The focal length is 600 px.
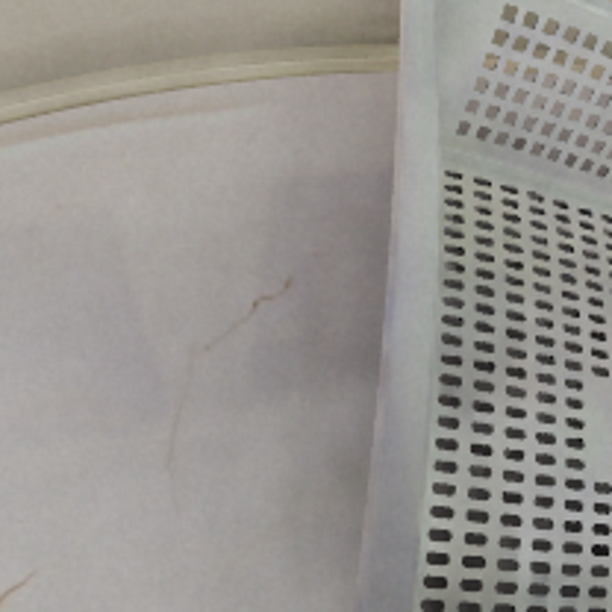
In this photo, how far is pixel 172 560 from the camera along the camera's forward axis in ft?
0.685

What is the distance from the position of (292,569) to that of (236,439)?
0.184ft

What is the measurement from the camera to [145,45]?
0.983 feet

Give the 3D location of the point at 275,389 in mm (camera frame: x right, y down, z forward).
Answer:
(-13, 35, 245)

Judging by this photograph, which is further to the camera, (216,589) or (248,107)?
(248,107)

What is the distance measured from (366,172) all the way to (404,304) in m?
0.169

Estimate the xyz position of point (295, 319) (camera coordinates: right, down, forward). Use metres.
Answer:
(-0.004, 0.006, 0.260)

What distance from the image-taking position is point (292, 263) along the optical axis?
0.272 meters

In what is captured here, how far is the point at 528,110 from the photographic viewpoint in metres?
0.283

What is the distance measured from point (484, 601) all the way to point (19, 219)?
10.64 inches

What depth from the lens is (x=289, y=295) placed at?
0.265 m

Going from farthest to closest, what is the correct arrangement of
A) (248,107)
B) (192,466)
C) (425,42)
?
(248,107), (192,466), (425,42)

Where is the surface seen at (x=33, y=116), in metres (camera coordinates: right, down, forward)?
(-0.148, -0.109, 0.298)

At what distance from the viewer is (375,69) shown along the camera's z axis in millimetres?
345

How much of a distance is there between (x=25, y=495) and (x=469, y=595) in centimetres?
18.3

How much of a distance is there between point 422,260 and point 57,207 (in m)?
0.193

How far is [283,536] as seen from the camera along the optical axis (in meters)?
0.219

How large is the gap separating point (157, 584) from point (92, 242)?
6.04 inches

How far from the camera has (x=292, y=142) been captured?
0.998ft

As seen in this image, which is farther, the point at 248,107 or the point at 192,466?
the point at 248,107

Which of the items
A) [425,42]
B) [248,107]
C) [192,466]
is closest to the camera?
[425,42]

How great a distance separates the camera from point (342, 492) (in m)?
0.229
